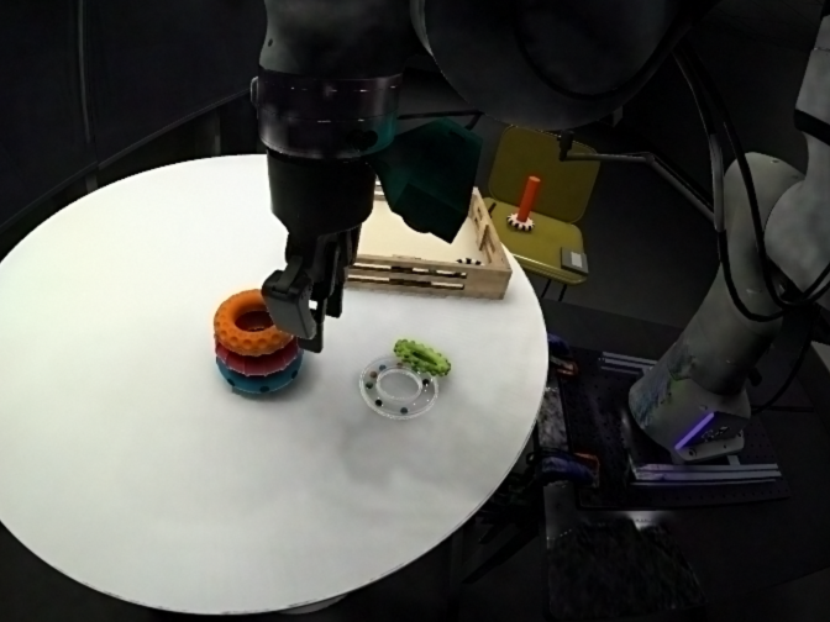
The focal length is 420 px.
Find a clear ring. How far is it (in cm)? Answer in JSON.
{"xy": [399, 405], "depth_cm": 40.7}
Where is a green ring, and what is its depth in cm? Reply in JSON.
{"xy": [399, 346], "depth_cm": 45.9}
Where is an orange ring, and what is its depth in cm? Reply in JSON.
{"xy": [226, 320], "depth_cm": 38.1}
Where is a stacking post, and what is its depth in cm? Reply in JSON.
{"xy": [530, 190], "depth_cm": 143.0}
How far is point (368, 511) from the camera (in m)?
0.331
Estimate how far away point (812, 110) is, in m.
0.273
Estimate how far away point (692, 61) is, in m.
0.159
